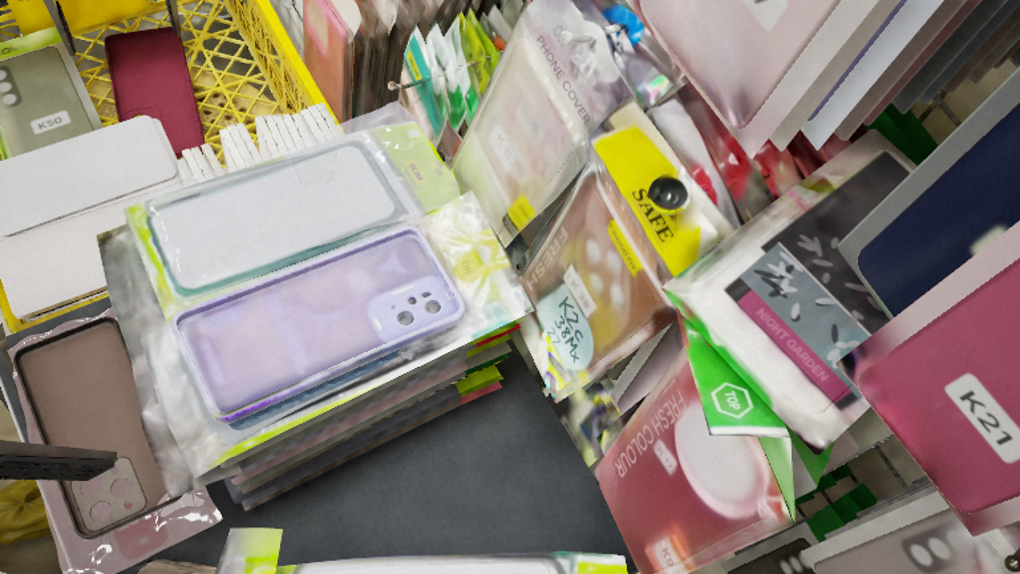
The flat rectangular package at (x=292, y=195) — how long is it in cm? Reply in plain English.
Best guess, 19.9cm.

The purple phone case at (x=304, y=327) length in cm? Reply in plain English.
I'd guess 17.4cm.

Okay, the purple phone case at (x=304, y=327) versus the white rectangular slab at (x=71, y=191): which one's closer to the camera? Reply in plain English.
Closer: the purple phone case

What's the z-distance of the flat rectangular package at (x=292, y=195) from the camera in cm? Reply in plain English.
The camera is 65.4cm from the flat rectangular package at (x=292, y=195).

